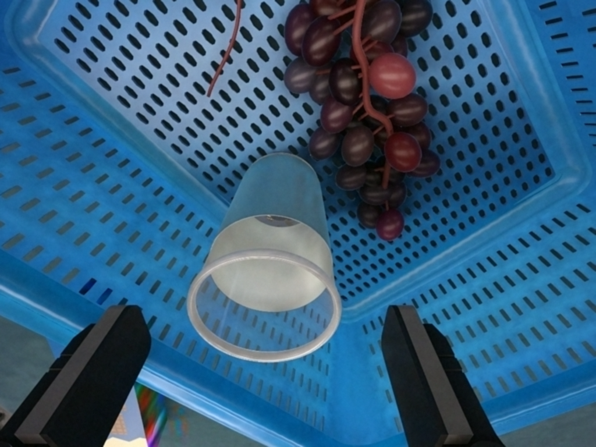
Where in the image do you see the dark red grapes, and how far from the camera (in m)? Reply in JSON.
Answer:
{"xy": [313, 66], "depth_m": 0.135}

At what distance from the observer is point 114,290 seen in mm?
128

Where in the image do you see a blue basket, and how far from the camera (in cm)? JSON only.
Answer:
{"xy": [556, 128], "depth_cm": 17.0}

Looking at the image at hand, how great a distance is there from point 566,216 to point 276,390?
205 mm

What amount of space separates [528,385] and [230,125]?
0.214 metres

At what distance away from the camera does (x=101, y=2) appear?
13.9 cm

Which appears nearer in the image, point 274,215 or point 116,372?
point 116,372

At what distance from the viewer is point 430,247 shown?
213mm

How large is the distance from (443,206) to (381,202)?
53 millimetres

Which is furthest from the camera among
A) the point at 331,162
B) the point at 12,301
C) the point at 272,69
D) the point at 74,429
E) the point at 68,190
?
the point at 331,162

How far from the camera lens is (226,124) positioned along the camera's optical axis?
168 millimetres

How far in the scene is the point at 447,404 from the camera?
0.209 feet

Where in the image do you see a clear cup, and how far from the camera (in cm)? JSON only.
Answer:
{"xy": [259, 278], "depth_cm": 15.0}

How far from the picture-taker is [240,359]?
15.8cm

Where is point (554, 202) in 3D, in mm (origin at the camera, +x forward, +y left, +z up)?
(189, -166, 13)

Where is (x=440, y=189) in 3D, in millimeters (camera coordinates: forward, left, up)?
(191, -93, 22)

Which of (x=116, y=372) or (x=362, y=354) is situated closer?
(x=116, y=372)

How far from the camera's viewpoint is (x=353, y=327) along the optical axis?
237 mm

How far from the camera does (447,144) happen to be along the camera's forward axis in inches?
6.90

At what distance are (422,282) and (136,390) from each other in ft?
0.818
